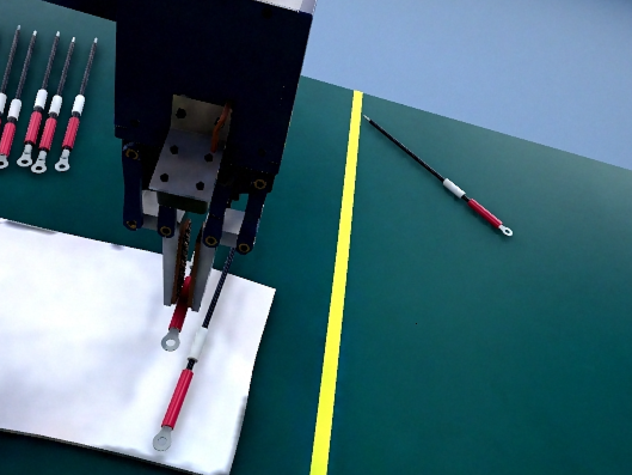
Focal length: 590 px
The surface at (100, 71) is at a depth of 59.0 centimetres.
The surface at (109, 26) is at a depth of 64.6 centimetres.
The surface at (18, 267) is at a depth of 41.4 centimetres.
